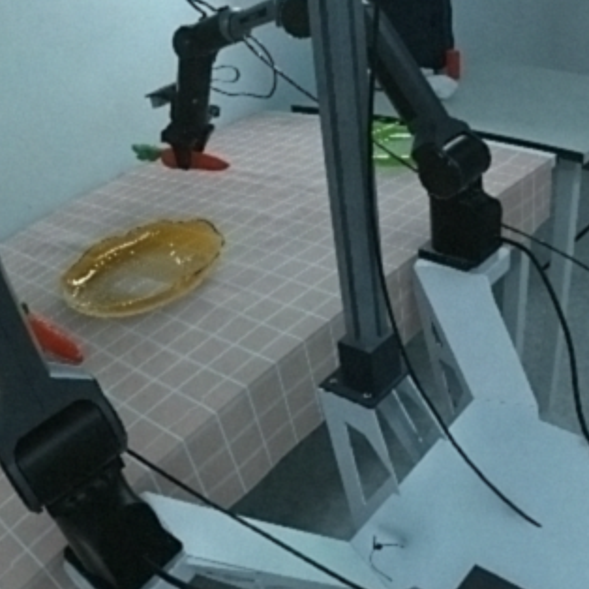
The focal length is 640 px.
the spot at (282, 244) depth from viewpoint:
963 mm
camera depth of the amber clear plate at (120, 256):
1013 mm
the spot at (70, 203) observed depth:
1322 mm
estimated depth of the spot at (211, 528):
573 mm
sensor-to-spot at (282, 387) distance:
736 mm
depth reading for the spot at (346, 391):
657 mm
